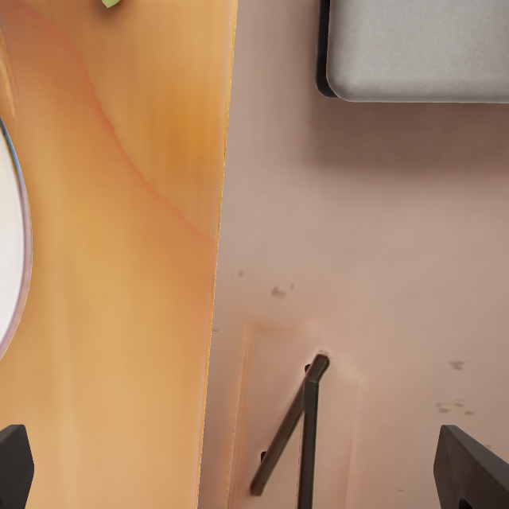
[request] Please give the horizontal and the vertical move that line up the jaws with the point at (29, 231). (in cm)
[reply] left: 6.5, then up: 2.2
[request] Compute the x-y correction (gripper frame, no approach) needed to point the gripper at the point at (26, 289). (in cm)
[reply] left: 7.0, then up: 0.1
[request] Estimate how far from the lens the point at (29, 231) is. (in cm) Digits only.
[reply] 17.3
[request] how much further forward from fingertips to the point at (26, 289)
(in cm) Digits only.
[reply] 6.7
